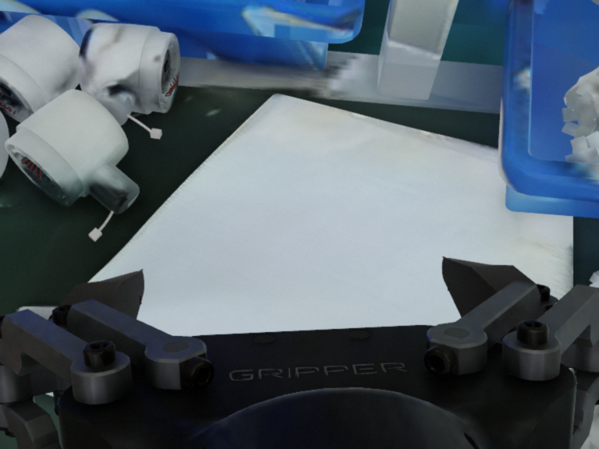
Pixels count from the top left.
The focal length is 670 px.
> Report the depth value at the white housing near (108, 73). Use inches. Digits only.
17.3
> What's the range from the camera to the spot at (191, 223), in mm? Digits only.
435
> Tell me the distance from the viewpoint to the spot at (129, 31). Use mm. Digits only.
445
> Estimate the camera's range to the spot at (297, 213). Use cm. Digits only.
44.1
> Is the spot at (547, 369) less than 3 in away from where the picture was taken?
no
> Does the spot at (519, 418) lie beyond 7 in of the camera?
no
